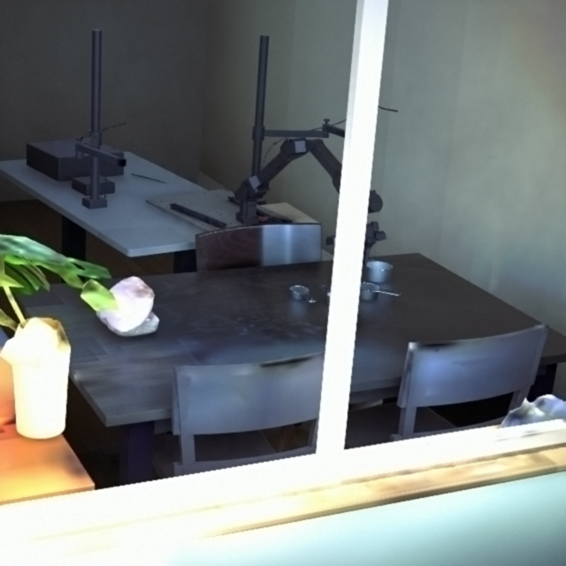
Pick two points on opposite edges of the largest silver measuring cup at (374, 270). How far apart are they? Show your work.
Physical size ≈ 8.4 cm
Edge pixels: (365, 267), (390, 275)
Size in pixels = √((390 - 365)² + (275 - 267)²) = 26 px
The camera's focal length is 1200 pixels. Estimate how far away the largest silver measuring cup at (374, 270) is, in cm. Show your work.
Distance = focal length · physical size / size in pixels = 1200 · 8.4 / 26 = 387.7 cm
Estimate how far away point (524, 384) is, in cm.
322.9
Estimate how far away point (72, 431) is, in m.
4.337
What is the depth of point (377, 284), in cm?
377.1
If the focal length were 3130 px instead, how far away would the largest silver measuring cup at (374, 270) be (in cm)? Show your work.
Distance = focal length · physical size / size in pixels = 3130 · 8.4 / 26 = 1011.2 cm
